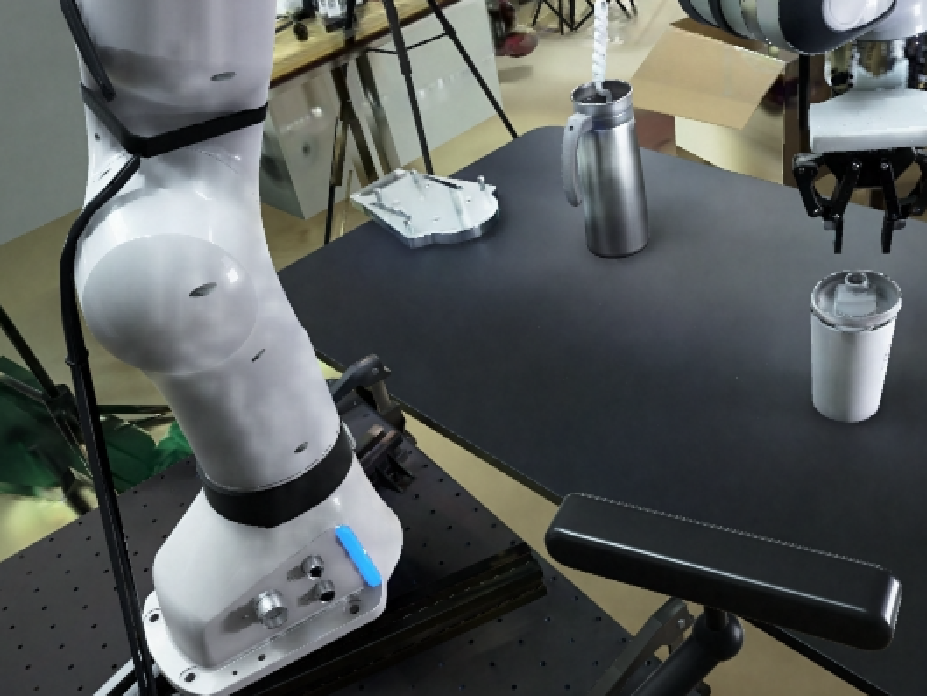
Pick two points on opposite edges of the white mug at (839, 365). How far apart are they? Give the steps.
Actual span ≈ 7.5 cm
Edges: (811, 364), (886, 369)
Span in the image = √((886 - 811)² + (369 - 364)²) = 75 px
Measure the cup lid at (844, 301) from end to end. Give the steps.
Actual span ≈ 8.6 cm
Edges: (811, 301), (900, 301)
Span in the image = 900 - 811 = 89 px
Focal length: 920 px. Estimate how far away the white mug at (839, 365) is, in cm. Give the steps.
Depth = focal length × actual span / span in the image = 920 × 7.5 / 75 = 92.0 cm
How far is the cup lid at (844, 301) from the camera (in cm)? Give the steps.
Depth = focal length × actual span / span in the image = 920 × 8.6 / 89 = 88.9 cm
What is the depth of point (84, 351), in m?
0.56
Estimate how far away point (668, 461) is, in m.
0.99
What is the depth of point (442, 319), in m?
1.26
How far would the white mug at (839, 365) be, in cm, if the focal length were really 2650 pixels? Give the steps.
Depth = focal length × actual span / span in the image = 2650 × 7.5 / 75 = 265.0 cm
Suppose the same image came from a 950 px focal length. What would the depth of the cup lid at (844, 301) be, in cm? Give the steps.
Depth = focal length × actual span / span in the image = 950 × 8.6 / 89 = 91.8 cm
